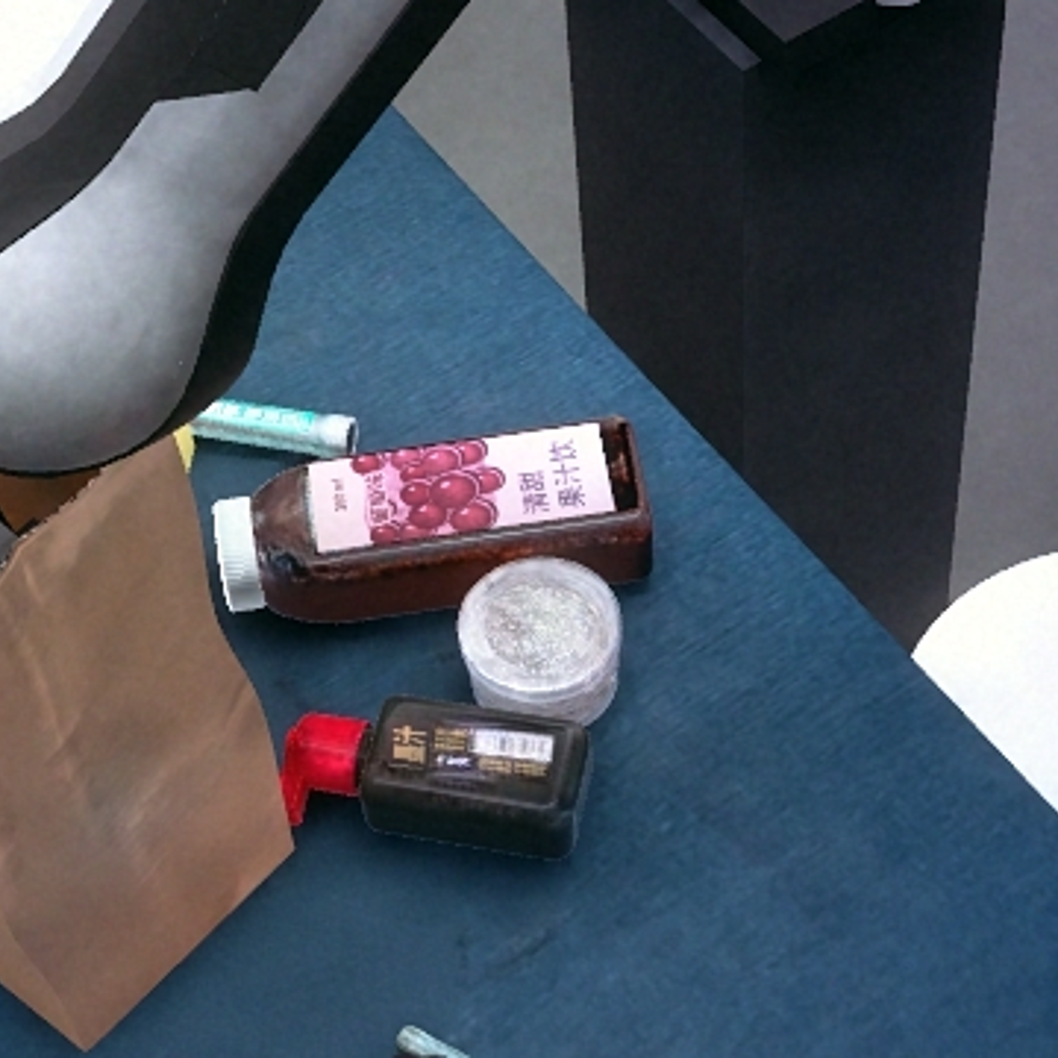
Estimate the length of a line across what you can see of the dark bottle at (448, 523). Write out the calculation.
True span ≈ 14.2 cm
Edges: (255, 551), (646, 495)
Apparent span = sqrt((646 - 255)^2 + (551 - 495)^2) = 395 px
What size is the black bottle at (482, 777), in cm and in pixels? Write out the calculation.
True span ≈ 8.1 cm
Edges: (356, 757), (587, 794)
Apparent span = sqrt((587 - 356)^2 + (794 - 757)^2) = 234 px
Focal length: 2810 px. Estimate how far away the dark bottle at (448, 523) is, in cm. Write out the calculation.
Distance = focal length * true span / apparent span = 2810 * 14.2 / 395 = 101.0 cm
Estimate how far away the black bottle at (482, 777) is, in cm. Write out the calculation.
Distance = focal length * true span / apparent span = 2810 * 8.1 / 234 = 97.3 cm
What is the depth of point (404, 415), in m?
1.105
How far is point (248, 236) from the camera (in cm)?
60.1
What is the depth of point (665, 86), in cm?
126.4
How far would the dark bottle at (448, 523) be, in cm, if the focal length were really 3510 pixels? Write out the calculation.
Distance = focal length * true span / apparent span = 3510 * 14.2 / 395 = 126.2 cm
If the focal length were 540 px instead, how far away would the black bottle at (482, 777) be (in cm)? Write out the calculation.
Distance = focal length * true span / apparent span = 540 * 8.1 / 234 = 18.7 cm
